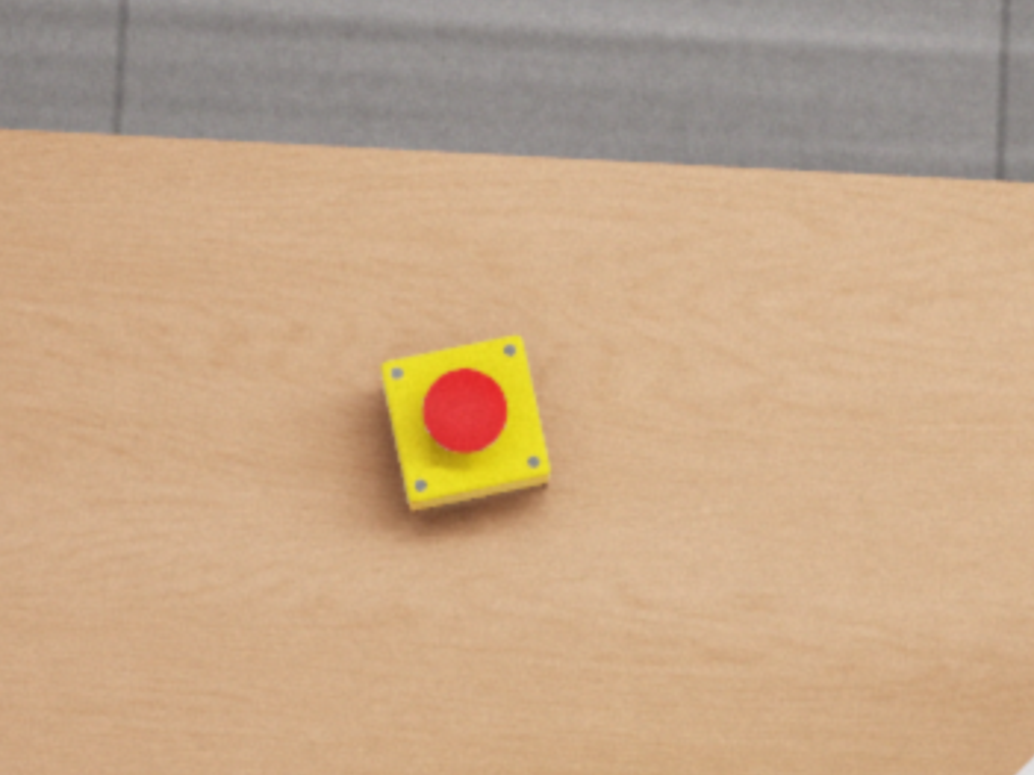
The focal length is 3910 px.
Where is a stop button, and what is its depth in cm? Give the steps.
Pixel: (443, 455)
Endpoints: (450, 348), (483, 503)
Span in the image = sqrt((483 - 450)^2 + (503 - 348)^2) = 158 px
True span: about 7.7 cm
Distance from the camera = focal length * true span / span in the image = 3910 * 7.7 / 158 = 190.6 cm
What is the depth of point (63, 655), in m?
1.867
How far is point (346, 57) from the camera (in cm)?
265.4
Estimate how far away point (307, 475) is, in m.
1.880
